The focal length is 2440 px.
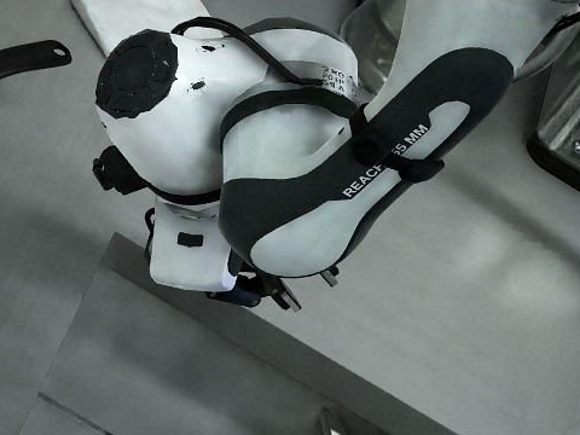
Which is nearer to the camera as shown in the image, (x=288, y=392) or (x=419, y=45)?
(x=419, y=45)

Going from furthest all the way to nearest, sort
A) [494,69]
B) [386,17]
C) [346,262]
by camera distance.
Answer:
[386,17] → [346,262] → [494,69]

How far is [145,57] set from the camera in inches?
66.51

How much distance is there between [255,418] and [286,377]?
0.195ft

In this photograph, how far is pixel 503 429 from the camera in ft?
6.975

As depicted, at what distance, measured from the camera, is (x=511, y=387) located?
7.126 ft

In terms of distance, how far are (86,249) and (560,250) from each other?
0.548m

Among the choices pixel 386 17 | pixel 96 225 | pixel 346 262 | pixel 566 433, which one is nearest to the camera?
pixel 566 433

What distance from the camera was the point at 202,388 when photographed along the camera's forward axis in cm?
216.7

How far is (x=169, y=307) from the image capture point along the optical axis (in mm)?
2122

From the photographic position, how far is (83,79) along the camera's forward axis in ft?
7.088

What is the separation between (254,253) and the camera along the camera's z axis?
1.660 meters

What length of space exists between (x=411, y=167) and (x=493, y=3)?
0.131 m

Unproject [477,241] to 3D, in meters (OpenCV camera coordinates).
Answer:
(0.176, 0.022, 2.296)

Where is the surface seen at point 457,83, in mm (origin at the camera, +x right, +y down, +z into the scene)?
(106, -84, 1543)

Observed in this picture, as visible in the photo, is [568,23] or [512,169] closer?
[568,23]

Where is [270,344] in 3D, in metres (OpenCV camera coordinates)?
(-0.017, 0.108, 2.079)

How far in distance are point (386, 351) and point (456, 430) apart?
0.092 metres

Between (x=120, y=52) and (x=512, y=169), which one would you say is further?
(x=512, y=169)

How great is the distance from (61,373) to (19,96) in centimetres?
26.3

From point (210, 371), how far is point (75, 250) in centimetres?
21.4

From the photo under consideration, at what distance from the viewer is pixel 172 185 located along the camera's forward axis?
1.745 meters

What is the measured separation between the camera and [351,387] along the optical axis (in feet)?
6.846
